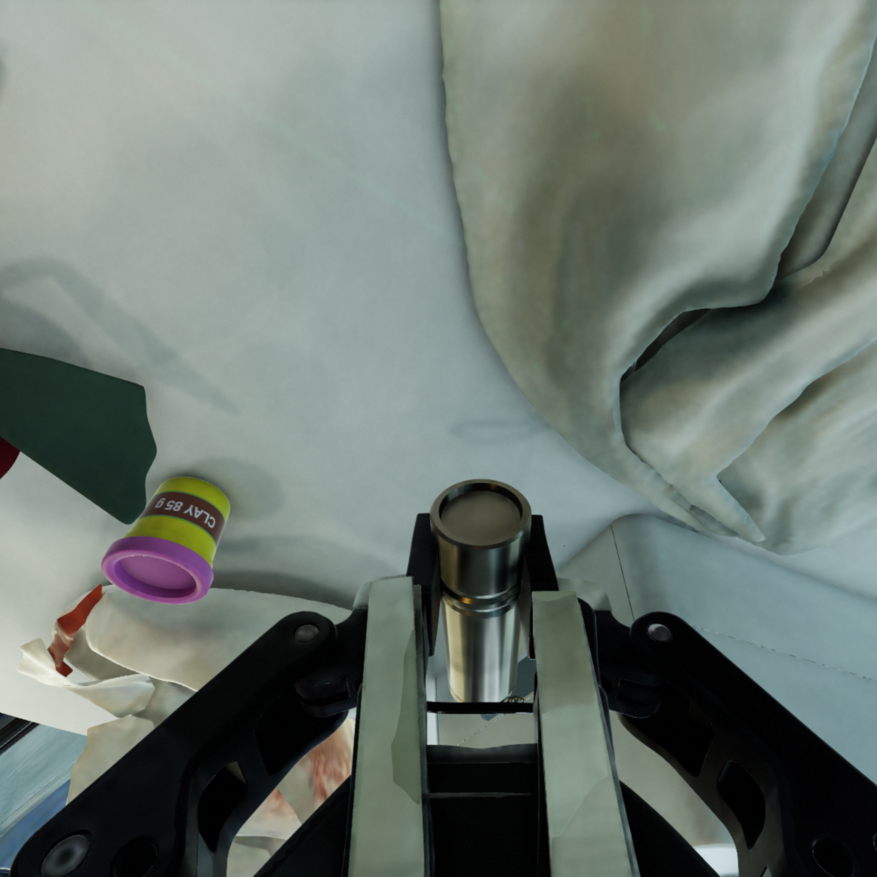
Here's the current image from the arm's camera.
how much to nudge the hand left or right for the red toy plant

16.4 cm to the left.

How far in front of the end effector tip, along its axis, is the red toy plant?

5.8 cm ahead.

